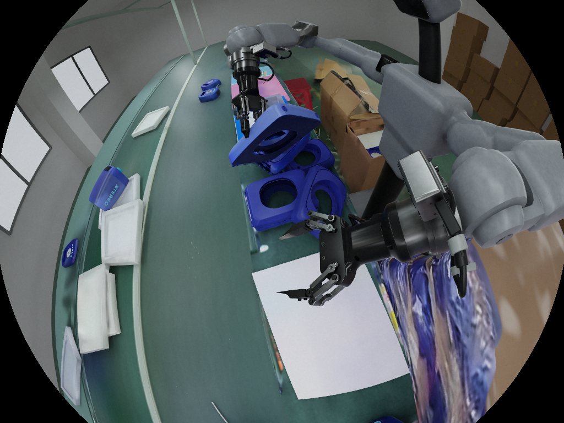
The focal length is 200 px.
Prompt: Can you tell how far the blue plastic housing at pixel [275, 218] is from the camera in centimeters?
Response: Somewhere near 61.7 centimetres.

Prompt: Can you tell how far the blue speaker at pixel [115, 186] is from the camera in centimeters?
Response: Somewhere near 82.0 centimetres.

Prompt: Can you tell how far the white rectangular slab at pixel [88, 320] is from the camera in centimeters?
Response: Somewhere near 49.4 centimetres.

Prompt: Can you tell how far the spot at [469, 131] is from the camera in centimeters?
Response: Somewhere near 27.7 centimetres.

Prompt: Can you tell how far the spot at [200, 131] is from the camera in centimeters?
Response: Somewhere near 110.0 centimetres.

